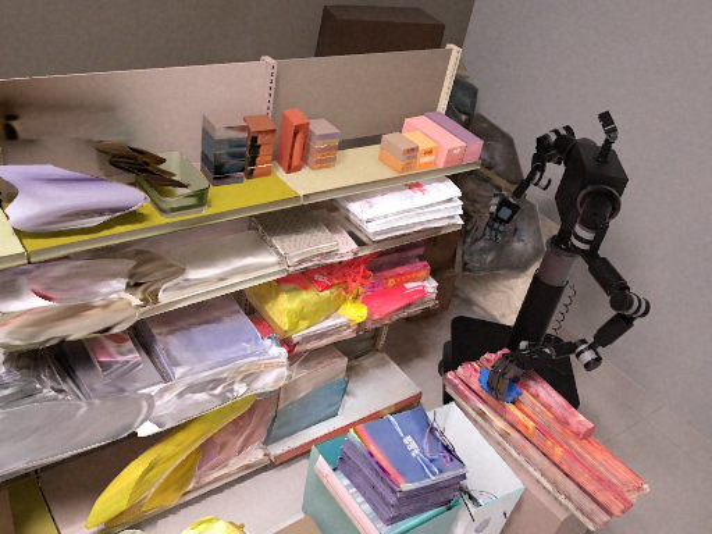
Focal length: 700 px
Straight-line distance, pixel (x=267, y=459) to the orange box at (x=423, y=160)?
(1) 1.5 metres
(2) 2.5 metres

1

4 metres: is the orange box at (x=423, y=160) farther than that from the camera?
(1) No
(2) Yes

1

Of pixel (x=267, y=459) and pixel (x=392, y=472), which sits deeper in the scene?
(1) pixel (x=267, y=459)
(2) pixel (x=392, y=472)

1

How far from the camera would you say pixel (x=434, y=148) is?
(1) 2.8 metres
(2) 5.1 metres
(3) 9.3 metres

1

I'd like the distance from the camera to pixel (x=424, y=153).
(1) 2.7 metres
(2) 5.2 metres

1

